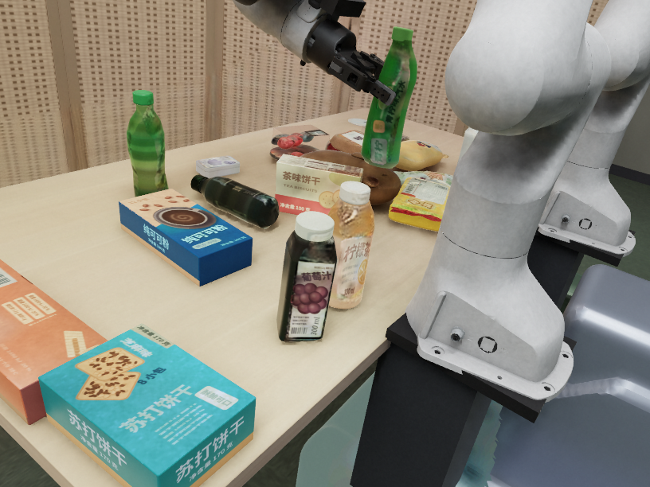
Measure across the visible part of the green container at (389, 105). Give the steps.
True size ~ 19.5 cm
Edges: (377, 166), (404, 40)
Apparent size = sqrt((404 - 377)**2 + (166 - 40)**2) = 129 px
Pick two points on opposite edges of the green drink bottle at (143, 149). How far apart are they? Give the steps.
True size ~ 5.6 cm
Edges: (128, 151), (164, 148)
Apparent size = sqrt((164 - 128)**2 + (151 - 148)**2) = 36 px
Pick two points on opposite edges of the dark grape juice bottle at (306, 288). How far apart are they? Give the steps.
True size ~ 6.4 cm
Edges: (280, 285), (331, 291)
Apparent size = sqrt((331 - 280)**2 + (291 - 285)**2) = 51 px
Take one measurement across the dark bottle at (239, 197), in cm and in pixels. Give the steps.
True size ~ 5.5 cm
Edges: (232, 214), (245, 185)
Apparent size = sqrt((245 - 232)**2 + (214 - 185)**2) = 32 px
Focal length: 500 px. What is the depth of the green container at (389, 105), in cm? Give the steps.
Distance = focal length * true size / apparent size = 500 * 19.5 / 129 = 75.6 cm
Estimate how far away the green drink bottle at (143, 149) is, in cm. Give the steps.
Distance = focal length * true size / apparent size = 500 * 5.6 / 36 = 77.8 cm
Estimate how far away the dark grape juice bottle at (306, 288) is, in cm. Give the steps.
Distance = focal length * true size / apparent size = 500 * 6.4 / 51 = 62.7 cm
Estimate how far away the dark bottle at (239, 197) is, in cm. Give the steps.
Distance = focal length * true size / apparent size = 500 * 5.5 / 32 = 85.9 cm
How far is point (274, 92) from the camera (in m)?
1.877
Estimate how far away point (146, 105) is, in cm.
78.2
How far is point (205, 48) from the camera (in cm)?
182.4
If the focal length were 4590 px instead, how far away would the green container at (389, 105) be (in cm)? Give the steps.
Distance = focal length * true size / apparent size = 4590 * 19.5 / 129 = 693.8 cm
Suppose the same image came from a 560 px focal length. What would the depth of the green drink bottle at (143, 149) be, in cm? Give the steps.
Distance = focal length * true size / apparent size = 560 * 5.6 / 36 = 87.1 cm
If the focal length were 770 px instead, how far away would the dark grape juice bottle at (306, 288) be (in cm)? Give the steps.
Distance = focal length * true size / apparent size = 770 * 6.4 / 51 = 96.6 cm
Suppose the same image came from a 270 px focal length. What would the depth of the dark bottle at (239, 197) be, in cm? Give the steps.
Distance = focal length * true size / apparent size = 270 * 5.5 / 32 = 46.4 cm
